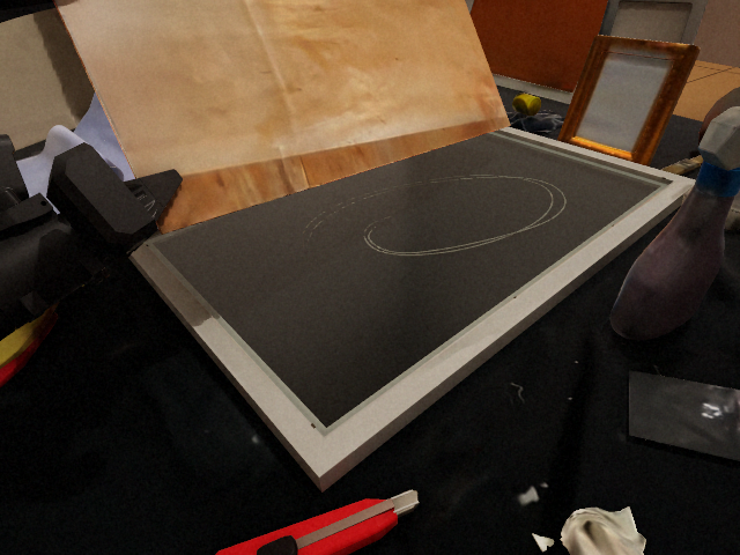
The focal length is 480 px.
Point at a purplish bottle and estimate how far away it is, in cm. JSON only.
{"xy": [663, 274], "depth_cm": 39.4}
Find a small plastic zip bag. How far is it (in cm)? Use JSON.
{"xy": [705, 413], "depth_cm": 37.0}
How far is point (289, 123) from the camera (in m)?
0.473
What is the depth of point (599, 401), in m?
0.384
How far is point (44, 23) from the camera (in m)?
0.985
